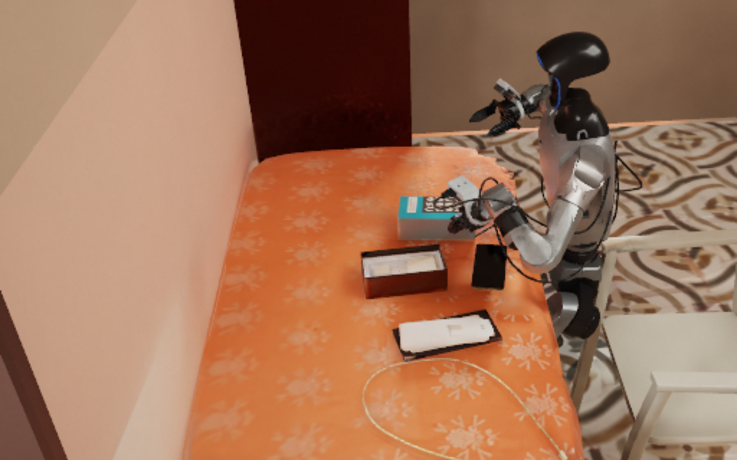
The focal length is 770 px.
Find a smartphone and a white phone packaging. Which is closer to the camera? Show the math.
Smartphone: at (494, 268), depth: about 175.0 cm
White phone packaging: at (416, 337), depth: about 156.3 cm
Depths: 156.3 < 175.0
Answer: white phone packaging
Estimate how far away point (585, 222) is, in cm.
168.4
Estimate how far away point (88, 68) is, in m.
1.035
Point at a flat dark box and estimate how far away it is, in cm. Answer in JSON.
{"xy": [429, 352], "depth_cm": 154.1}
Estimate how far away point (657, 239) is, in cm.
200.1
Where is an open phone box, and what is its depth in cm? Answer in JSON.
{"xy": [370, 283], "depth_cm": 167.4}
